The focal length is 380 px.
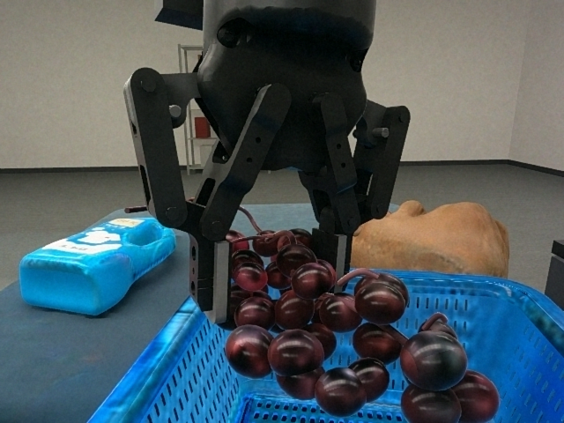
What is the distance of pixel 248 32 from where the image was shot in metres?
0.15

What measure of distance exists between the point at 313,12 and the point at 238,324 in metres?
0.12

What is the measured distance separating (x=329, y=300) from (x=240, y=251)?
0.06 metres

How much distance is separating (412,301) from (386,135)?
0.567 feet

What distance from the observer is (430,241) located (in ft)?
1.39

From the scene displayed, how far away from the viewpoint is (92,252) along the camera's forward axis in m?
0.46

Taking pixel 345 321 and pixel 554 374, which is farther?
pixel 554 374

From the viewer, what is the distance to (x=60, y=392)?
13.28 inches

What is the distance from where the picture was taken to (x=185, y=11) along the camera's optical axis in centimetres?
19.8

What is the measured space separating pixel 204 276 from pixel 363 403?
0.261 feet

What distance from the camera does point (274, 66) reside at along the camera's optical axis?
0.16 m

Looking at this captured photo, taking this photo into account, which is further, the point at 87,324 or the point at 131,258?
the point at 131,258

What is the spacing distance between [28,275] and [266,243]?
39.5 centimetres

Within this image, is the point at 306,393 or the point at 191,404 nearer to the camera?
the point at 306,393

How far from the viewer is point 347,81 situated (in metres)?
0.18

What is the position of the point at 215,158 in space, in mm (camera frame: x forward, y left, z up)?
(176, 31, 25)

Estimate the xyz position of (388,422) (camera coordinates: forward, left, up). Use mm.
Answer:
(296, -83, -164)

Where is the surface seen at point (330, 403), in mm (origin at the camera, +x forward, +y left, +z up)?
(121, -16, -61)

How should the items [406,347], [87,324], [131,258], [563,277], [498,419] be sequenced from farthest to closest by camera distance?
1. [563,277]
2. [131,258]
3. [87,324]
4. [498,419]
5. [406,347]

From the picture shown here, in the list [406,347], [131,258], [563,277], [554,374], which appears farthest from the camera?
[563,277]

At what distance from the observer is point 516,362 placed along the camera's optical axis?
27.2 cm

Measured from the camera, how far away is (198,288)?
0.16 m

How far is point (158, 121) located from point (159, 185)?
2.4cm
